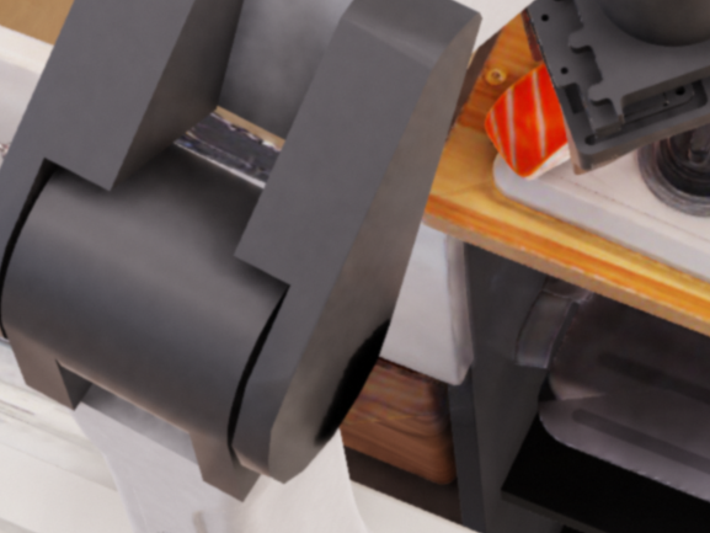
<question>Distance from camera: which is greater, the point at column 635, row 37 or the point at column 126, row 44?</question>
<answer>The point at column 635, row 37.</answer>
<question>Distance from camera: which is greater, the point at column 709, row 196 or the point at column 482, row 404?</question>
<answer>The point at column 482, row 404.</answer>
<question>Distance from camera: which is greater, the point at column 261, row 408 or the point at column 708, row 448?</question>
<answer>The point at column 708, row 448.</answer>
<question>Can you tell how far the point at column 570, row 358 is from the camera? Round it.</question>
<answer>1.5 m.</answer>
